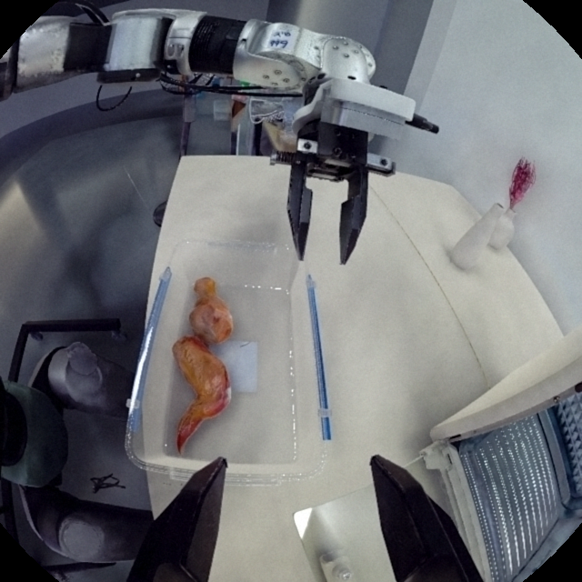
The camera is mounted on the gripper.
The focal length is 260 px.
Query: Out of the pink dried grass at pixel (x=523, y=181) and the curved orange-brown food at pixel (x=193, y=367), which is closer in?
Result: The curved orange-brown food is closer to the camera.
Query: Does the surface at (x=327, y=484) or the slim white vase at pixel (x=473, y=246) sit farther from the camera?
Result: The slim white vase at pixel (x=473, y=246) is deeper.
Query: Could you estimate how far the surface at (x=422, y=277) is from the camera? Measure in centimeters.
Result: It's roughly 34.3 centimeters from the lens.
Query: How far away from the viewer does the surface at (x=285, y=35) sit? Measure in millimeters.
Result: Close to 132 millimeters.
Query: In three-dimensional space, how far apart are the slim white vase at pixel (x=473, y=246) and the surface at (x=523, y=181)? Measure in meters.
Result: About 0.267 meters.
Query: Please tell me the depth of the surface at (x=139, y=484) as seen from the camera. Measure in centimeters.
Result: Roughly 63.2 centimeters.
